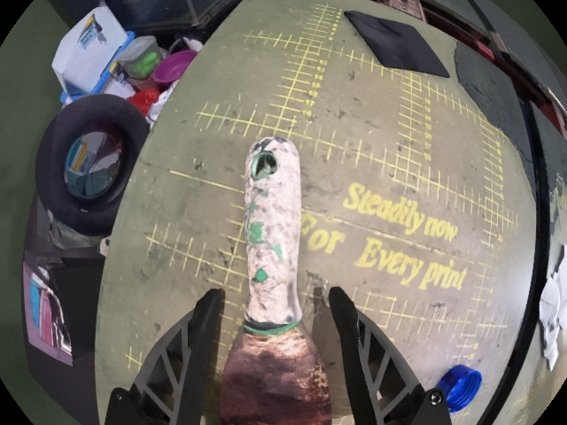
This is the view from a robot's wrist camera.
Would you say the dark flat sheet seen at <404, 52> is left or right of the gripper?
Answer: right
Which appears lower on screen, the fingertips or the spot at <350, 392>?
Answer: the spot at <350, 392>
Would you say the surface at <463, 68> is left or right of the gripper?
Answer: right
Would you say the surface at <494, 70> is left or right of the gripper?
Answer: right
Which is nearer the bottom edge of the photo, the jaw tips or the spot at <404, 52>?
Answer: the jaw tips
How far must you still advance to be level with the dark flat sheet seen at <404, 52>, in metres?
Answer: 0.169
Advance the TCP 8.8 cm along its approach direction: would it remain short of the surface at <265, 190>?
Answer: nope
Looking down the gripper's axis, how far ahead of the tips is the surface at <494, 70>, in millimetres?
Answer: 201
